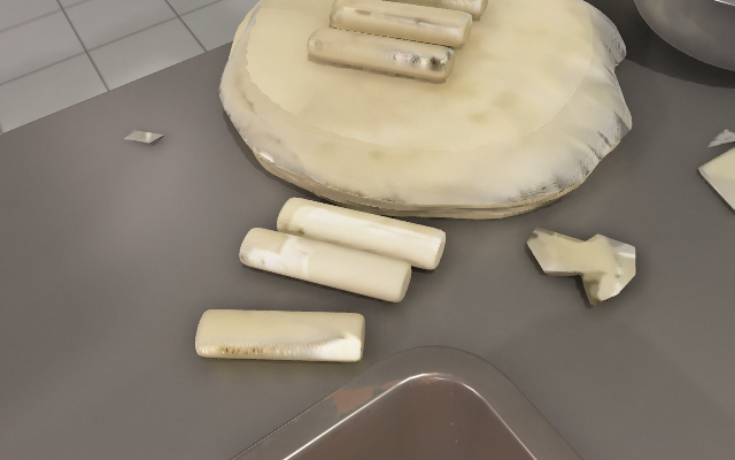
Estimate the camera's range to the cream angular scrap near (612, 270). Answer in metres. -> about 0.287 m
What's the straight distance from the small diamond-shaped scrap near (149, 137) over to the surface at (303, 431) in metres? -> about 0.233 m
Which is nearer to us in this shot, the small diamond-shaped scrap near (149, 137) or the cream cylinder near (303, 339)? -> the cream cylinder
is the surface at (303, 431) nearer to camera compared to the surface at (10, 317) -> yes
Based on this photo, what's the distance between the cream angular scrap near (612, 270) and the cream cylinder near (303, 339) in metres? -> about 0.139 m
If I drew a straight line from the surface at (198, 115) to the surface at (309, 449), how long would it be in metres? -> about 0.247 m
